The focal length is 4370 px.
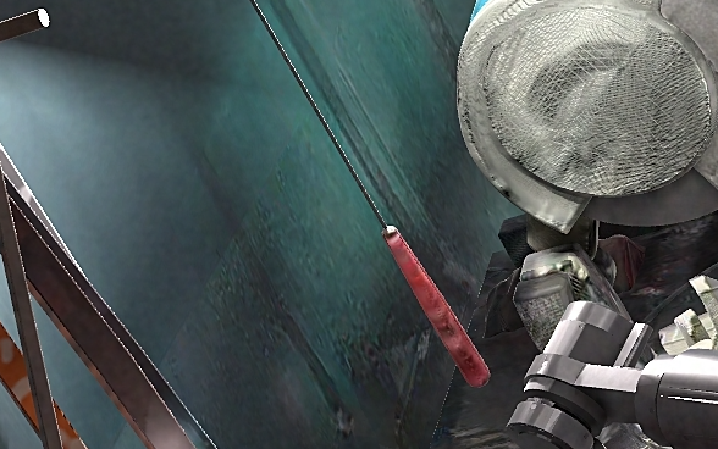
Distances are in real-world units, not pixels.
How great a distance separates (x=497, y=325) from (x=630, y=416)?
3.346 ft

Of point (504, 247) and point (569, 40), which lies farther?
point (504, 247)

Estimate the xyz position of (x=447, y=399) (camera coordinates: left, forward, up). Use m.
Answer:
(-0.079, 3.895, -0.156)

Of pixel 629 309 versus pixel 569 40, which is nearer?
pixel 569 40

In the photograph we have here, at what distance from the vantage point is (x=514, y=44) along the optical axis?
3.44m

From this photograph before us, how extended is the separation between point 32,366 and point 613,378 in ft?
1.27

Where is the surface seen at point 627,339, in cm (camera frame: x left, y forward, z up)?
(-18.1, 294.3, -7.8)

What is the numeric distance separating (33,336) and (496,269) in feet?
3.86

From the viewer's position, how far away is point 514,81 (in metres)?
3.46

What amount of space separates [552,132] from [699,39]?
149 millimetres

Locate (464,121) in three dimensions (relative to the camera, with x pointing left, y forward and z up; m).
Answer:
(-0.085, 3.500, 0.083)

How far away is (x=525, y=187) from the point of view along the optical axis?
352.8 cm

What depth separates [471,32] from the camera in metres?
3.45

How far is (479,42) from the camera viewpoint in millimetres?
3452

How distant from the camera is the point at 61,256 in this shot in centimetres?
316.4

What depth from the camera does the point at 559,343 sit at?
294.3cm

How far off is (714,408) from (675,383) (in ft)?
0.13

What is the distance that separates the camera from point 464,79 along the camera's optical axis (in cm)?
347.6

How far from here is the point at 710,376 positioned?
281.8cm

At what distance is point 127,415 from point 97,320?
74mm
